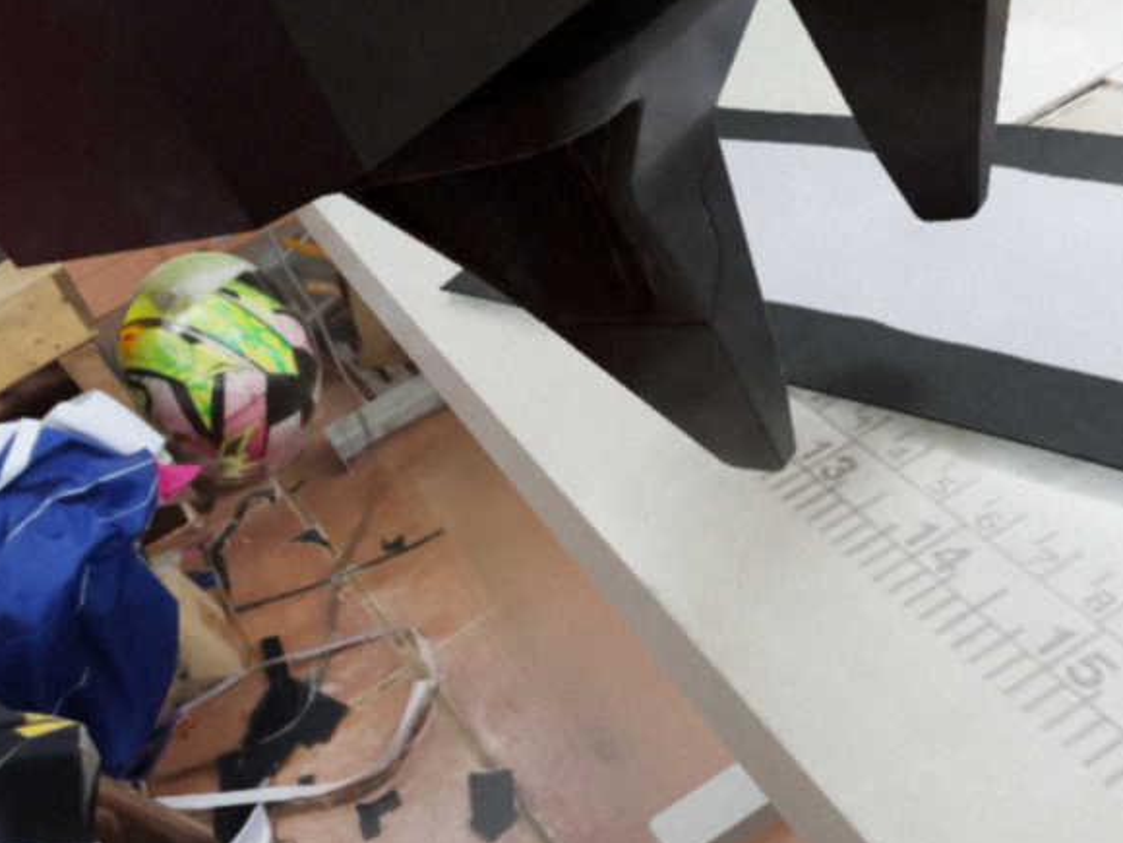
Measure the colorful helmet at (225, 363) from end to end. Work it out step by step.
Actual size ≈ 30.1 cm
Endpoints: (150, 273), (293, 445)
Size in pixels = √((293 − 150)² + (445 − 273)²) = 224 px
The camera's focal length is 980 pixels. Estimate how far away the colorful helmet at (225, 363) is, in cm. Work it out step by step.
Distance from the camera = focal length × actual size / size in pixels = 980 × 30.1 / 224 = 131.7 cm
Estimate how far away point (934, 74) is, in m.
0.156
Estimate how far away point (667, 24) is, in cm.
7.5
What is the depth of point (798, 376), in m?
0.183
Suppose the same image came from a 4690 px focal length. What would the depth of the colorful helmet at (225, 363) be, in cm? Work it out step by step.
Distance from the camera = focal length × actual size / size in pixels = 4690 × 30.1 / 224 = 630.2 cm
